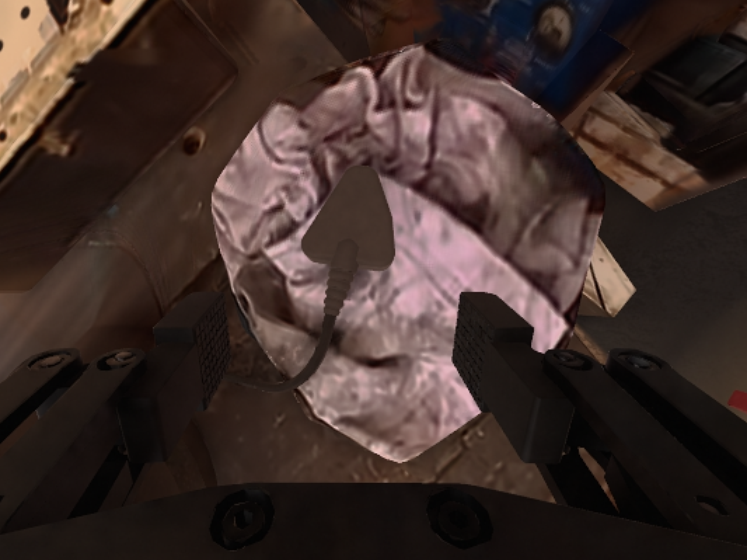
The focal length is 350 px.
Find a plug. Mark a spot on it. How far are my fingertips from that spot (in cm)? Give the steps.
Where the fingertips would meet: pixel (342, 335), depth: about 7.8 cm
Plug: pixel (341, 225), depth: about 12.8 cm
Forward = object depth - fingertip depth = 12.8 - 7.8 = 5.0 cm
Right of the fingertips: about 0.0 cm
Down from the fingertips: about -3.2 cm
Total distance = sqrt(forward^2 + right^2 + down^2) = sqrt(5.0^2 + 0.0^2 + (-3.2)^2) = 5.9 cm
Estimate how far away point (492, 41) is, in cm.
30.2
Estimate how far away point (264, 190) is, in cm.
15.9
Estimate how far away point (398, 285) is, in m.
0.144
